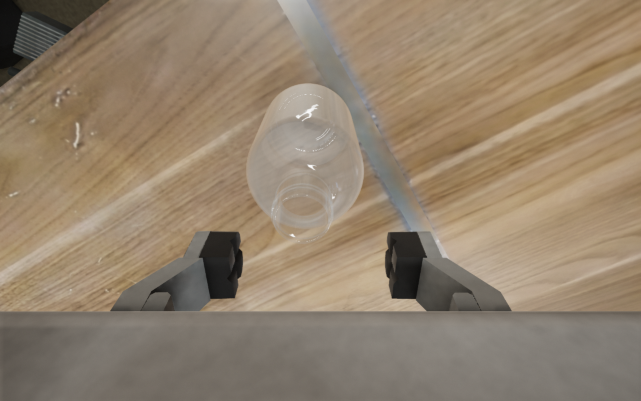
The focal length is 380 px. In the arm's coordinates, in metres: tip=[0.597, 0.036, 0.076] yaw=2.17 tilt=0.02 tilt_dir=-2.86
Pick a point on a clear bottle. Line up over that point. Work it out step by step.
Clear bottle: at (313, 187)
Going straight down, the gripper lands at: (315, 122)
Error right in the picture ≈ 0.001 m
Error up in the picture ≈ 0.010 m (as if seen from straight overhead; perspective puts the point's pixel below the landing spot)
Picture right, in the arm's axes = (cos(yaw), sin(yaw)) = (cos(2.17), sin(2.17)) = (-0.564, 0.826)
Picture up, in the arm's axes = (-sin(yaw), cos(yaw)) = (-0.826, -0.564)
Move = error right * picture right + error up * picture up = 0.001 * (-0.564, 0.826) + 0.010 * (-0.826, -0.564) = (-0.009, -0.005) m
Target = tip + move = (0.597, 0.036) + (-0.009, -0.005) = (0.588, 0.031) m
Length of the move = sqrt((-0.009)^2 + (-0.005)^2) = 0.010 m
Lined up already (within 0.02 m)? 0.010 < 0.02, so yes
